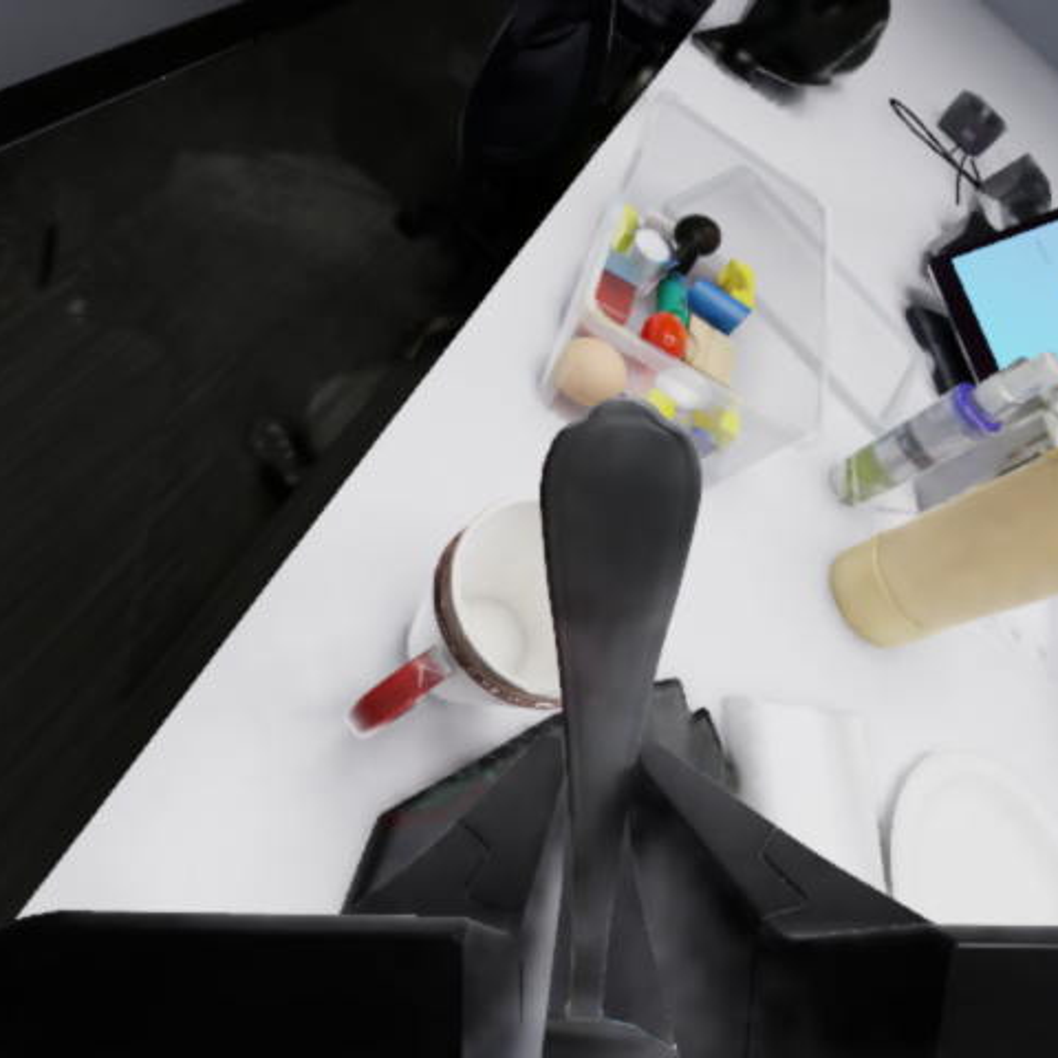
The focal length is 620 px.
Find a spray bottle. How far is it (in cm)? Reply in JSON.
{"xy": [957, 415], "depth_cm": 49.6}
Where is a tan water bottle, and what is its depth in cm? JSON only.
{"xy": [1019, 514], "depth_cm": 41.1}
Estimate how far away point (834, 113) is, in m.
1.05
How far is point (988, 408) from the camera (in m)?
0.49
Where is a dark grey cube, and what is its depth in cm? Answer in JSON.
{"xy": [964, 128], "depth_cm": 124.0}
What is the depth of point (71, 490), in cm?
101.5
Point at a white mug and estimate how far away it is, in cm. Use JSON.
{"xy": [444, 673], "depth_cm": 27.3}
